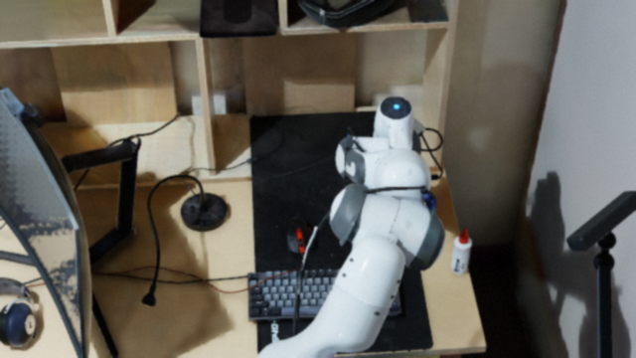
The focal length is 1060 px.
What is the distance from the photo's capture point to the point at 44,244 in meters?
2.32

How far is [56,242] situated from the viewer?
86.22 inches

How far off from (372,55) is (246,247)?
0.66m

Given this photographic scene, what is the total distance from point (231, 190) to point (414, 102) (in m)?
0.62

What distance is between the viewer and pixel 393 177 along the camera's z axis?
1.97 m

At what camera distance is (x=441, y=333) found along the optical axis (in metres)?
2.45

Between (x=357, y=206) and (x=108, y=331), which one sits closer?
(x=357, y=206)

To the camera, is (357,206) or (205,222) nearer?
(357,206)

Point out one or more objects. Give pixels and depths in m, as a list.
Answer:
- white glue bottle (463, 255): 2.520 m
- black gooseneck desk lamp (194, 218): 2.674 m
- webcam (28, 111): 2.181 m
- monitor (26, 156): 2.205 m

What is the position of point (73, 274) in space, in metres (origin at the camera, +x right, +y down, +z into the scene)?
(-0.490, 0.192, 2.116)

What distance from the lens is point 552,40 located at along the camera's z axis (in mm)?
2905

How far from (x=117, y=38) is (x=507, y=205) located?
58.05 inches

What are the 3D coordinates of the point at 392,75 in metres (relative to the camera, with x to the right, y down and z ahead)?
(0.207, -0.290, 2.954)

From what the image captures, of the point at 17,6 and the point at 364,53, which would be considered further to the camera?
the point at 364,53

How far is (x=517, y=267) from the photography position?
3444 mm

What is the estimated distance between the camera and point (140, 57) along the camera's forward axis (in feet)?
9.09

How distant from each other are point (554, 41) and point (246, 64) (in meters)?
0.84

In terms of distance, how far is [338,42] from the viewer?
9.141 feet
